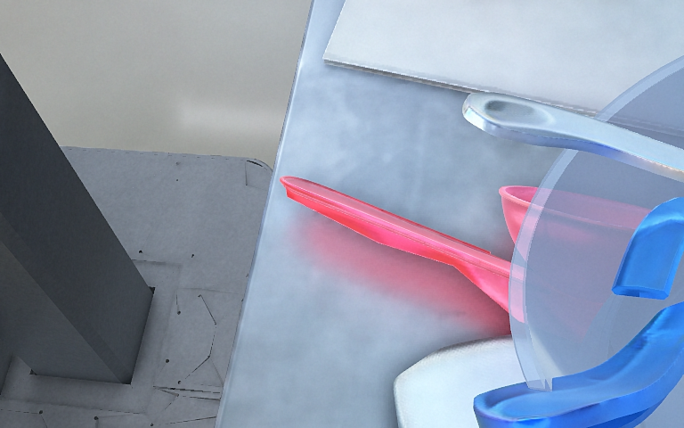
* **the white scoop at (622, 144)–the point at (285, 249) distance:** 10.3 in
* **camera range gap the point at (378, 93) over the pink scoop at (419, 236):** 3.4 in
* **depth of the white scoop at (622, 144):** 11.7 in
